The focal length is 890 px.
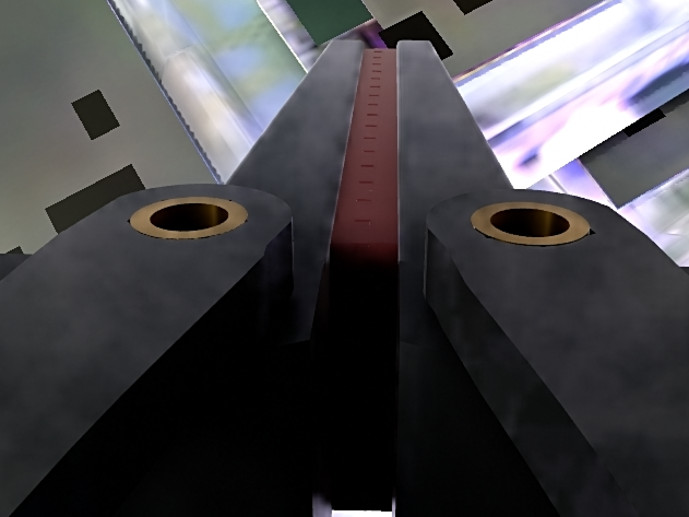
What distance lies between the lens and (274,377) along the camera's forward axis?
4.4cm

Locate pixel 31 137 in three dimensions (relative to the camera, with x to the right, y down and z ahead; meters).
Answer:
(-0.052, -0.020, 0.148)

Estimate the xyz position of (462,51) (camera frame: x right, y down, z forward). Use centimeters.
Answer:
(2.0, -3.5, 15.2)

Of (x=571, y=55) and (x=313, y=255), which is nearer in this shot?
(x=313, y=255)

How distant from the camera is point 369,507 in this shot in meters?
0.065

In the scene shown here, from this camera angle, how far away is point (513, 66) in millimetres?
153

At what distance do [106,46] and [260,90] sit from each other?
2.8 centimetres

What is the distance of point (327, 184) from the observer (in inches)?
2.60

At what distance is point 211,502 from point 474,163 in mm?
35

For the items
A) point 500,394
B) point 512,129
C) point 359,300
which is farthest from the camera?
point 512,129

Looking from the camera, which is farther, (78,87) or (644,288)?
(78,87)

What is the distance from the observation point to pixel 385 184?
69 mm

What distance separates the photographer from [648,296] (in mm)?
38

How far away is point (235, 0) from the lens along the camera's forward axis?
0.161 m

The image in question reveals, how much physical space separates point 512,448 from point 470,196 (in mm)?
14

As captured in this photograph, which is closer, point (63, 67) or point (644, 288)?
point (644, 288)

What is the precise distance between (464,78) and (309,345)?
0.116 m

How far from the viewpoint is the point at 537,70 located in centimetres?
15.3

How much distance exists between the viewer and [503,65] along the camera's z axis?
15.3 cm

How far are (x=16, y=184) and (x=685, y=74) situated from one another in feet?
0.383

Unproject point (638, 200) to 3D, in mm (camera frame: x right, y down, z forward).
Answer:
(52, -10, 158)

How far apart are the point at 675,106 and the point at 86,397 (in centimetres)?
15.1

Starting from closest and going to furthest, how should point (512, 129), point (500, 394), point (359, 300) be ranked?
point (500, 394)
point (359, 300)
point (512, 129)
